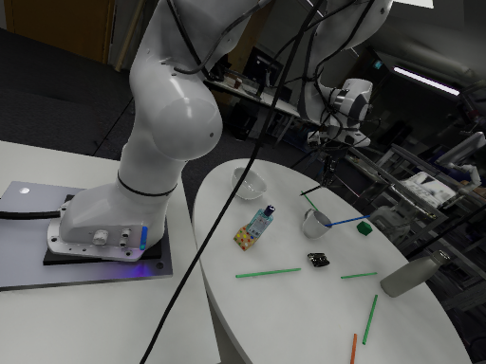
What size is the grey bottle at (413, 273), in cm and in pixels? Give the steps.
Actual size ~ 21.7 cm
Endpoints: (383, 290), (437, 260)
Apparent size = sqrt((437 - 383)**2 + (290 - 260)**2) = 62 px
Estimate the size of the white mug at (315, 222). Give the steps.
Actual size ~ 12.2 cm
Endpoints: (304, 234), (324, 214)
Apparent size = sqrt((324 - 304)**2 + (234 - 214)**2) = 28 px
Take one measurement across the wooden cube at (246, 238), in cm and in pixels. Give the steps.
Actual size ~ 6.1 cm
Endpoints: (239, 229), (251, 245)
Apparent size = sqrt((251 - 239)**2 + (245 - 229)**2) = 20 px
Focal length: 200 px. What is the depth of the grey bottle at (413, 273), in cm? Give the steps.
Distance from the camera = focal length * actual size / apparent size = 200 * 21.7 / 62 = 70.0 cm
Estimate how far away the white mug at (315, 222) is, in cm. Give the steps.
Distance from the camera = focal length * actual size / apparent size = 200 * 12.2 / 28 = 87.1 cm
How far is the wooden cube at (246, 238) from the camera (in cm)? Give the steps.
Distance from the camera = focal length * actual size / apparent size = 200 * 6.1 / 20 = 61.0 cm
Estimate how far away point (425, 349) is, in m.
0.667
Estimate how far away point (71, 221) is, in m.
0.379
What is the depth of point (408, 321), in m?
0.732
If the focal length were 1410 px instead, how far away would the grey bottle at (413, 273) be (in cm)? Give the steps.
Distance from the camera = focal length * actual size / apparent size = 1410 * 21.7 / 62 = 493.5 cm
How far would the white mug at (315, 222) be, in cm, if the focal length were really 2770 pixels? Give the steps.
Distance from the camera = focal length * actual size / apparent size = 2770 * 12.2 / 28 = 1206.9 cm
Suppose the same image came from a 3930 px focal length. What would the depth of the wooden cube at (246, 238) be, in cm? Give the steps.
Distance from the camera = focal length * actual size / apparent size = 3930 * 6.1 / 20 = 1198.7 cm
